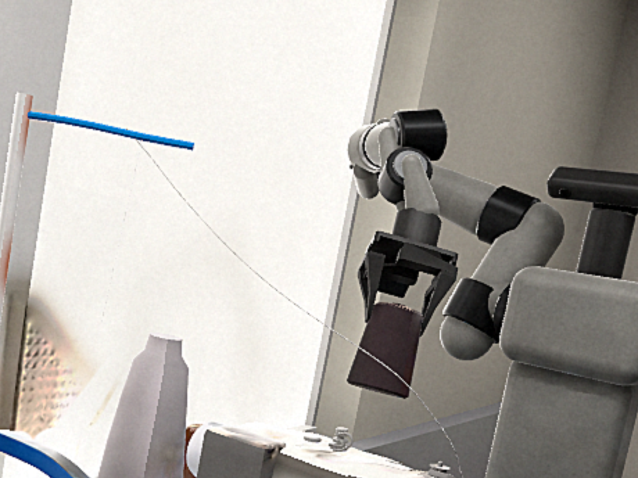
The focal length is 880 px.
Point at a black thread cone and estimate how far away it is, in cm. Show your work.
Location: (395, 330)
Edges: (376, 391), (399, 303)
Apparent size = sqrt((399 - 376)^2 + (391 - 303)^2) = 91 px
Physical size ≈ 10.6 cm
Distance from the camera = focal length * physical size / apparent size = 880 * 10.6 / 91 = 102.5 cm
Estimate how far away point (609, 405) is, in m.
1.160
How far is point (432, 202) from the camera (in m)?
1.053
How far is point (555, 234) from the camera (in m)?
1.264
